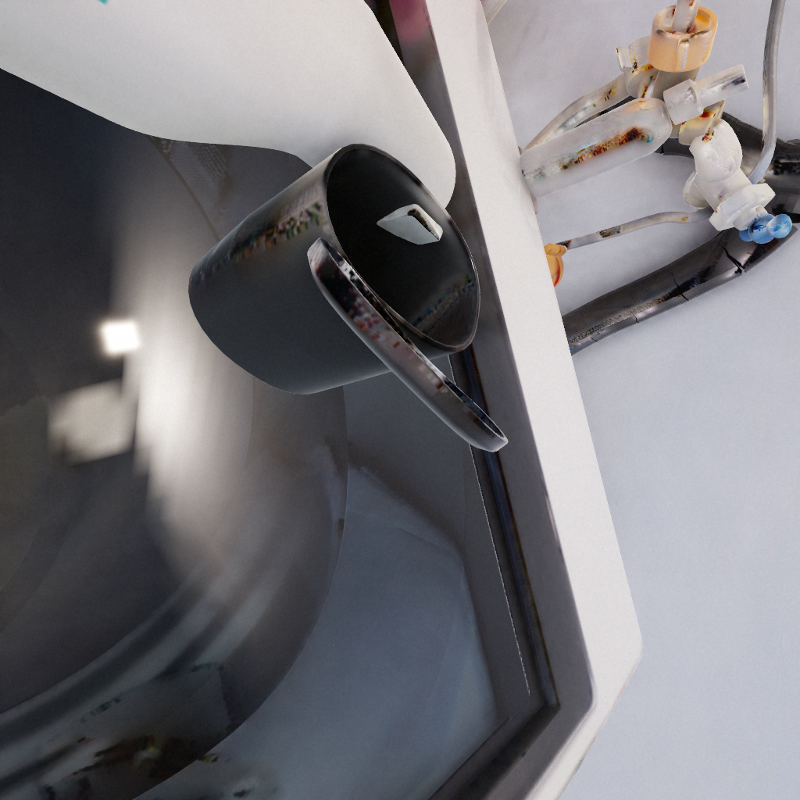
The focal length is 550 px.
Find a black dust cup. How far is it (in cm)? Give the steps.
Pixel: (359, 252)
Edges: (293, 392), (472, 258)
Apparent span = √((472 - 293)² + (392 - 258)²) = 224 px
True span ≈ 7.4 cm
Depth = focal length × true span / apparent span = 550 × 7.4 / 224 = 18.2 cm
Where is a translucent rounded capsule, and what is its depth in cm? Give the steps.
Pixel: (578, 162)
Edges: (585, 122), (608, 170)
Apparent span = √((608 - 585)² + (170 - 122)²) = 53 px
True span ≈ 3.5 cm
Depth = focal length × true span / apparent span = 550 × 3.5 / 53 = 36.3 cm
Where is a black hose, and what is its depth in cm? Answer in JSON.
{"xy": [676, 278], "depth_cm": 47.6}
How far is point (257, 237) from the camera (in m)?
0.144
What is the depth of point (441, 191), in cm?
25.0
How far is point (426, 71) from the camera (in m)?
0.309
